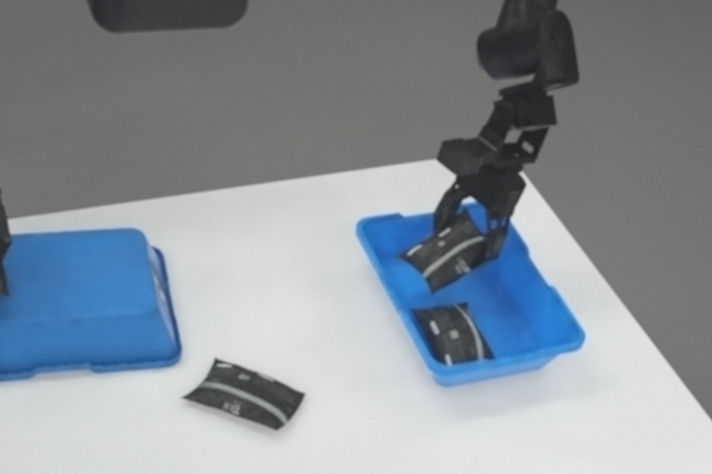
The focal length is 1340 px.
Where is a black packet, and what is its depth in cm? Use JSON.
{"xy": [462, 237], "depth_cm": 192.8}
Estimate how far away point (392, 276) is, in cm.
199.9
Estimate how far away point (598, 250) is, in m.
3.292
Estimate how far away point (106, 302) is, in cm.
176.7
